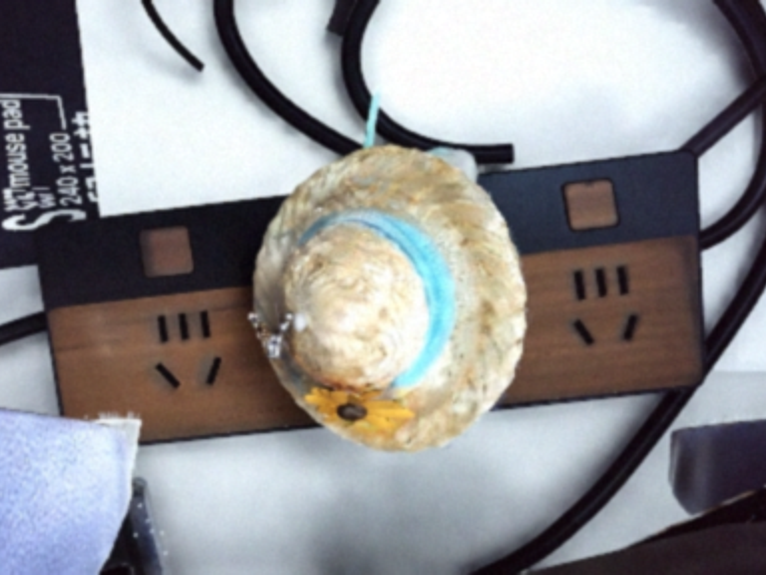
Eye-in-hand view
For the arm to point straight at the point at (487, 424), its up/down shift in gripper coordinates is 3 cm down.
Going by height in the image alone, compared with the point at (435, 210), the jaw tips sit lower.
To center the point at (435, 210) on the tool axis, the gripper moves 2 cm to the right and 4 cm up.
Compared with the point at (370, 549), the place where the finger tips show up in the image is higher.
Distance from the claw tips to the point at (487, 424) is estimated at 15 cm.
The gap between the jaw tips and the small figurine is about 4 cm.
